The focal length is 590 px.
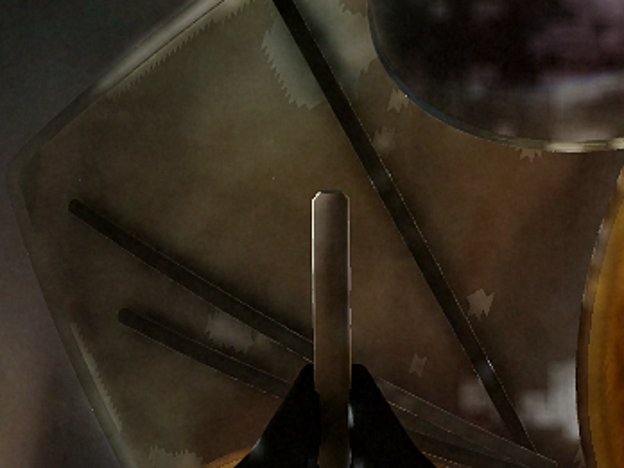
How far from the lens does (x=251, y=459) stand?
0.235 feet

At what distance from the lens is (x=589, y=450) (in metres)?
0.132

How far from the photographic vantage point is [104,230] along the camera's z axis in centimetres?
26.1

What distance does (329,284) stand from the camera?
87 millimetres

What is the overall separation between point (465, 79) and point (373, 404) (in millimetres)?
82

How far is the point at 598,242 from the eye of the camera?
12.9 centimetres

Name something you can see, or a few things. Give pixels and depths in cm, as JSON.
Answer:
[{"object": "dark chopstick", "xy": [422, 259], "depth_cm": 20.7}]

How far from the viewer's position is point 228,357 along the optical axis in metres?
0.241

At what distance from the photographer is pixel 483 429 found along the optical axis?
203 mm

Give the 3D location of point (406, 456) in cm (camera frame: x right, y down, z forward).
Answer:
(1.2, 2.9, 7.2)

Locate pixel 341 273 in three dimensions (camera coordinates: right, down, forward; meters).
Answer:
(0.004, 0.006, 0.087)

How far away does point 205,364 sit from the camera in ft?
0.798
